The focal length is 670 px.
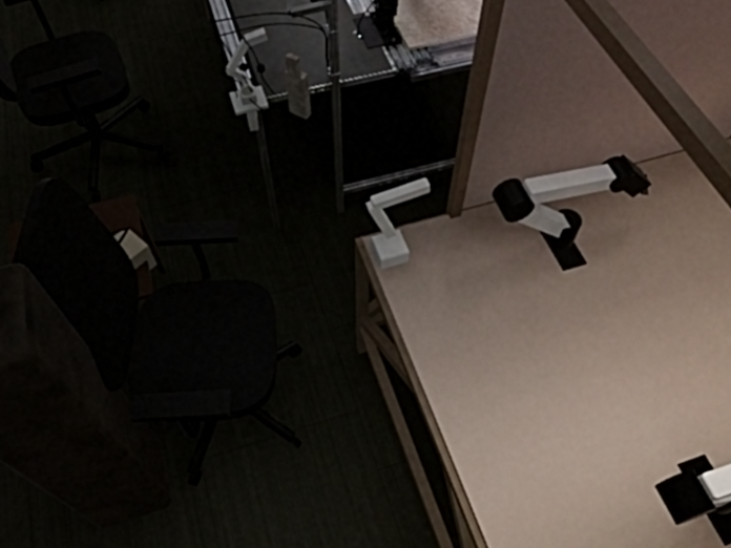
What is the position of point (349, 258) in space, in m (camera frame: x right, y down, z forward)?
(-0.071, -0.066, 2.907)

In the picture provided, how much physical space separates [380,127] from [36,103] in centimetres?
154.5

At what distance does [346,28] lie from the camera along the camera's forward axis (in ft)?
8.392

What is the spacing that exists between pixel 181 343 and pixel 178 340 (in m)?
0.016

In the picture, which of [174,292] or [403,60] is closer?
[174,292]

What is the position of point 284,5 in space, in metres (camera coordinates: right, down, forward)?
(-0.321, -1.056, 2.630)

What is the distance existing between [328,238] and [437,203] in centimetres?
53.5

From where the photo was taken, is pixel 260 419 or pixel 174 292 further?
pixel 260 419

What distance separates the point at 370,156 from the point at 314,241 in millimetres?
560

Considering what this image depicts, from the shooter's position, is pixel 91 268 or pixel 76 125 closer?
pixel 91 268

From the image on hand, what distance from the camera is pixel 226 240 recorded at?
2.112 m

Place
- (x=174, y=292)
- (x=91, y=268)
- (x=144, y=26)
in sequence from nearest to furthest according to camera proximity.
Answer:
(x=91, y=268), (x=174, y=292), (x=144, y=26)

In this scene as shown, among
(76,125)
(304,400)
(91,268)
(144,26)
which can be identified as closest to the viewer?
(91,268)

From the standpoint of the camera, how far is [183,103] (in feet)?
11.210

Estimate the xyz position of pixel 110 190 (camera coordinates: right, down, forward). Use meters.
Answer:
(-1.186, -0.388, 3.106)

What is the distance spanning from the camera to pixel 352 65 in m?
2.447

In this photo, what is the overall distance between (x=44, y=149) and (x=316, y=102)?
1318mm

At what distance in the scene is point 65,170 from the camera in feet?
10.403

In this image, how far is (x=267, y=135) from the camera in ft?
10.816

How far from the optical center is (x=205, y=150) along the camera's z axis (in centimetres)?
324.3

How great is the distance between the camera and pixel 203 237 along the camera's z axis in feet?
6.886

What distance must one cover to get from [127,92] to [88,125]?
369 millimetres

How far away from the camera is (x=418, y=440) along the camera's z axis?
2.475 m
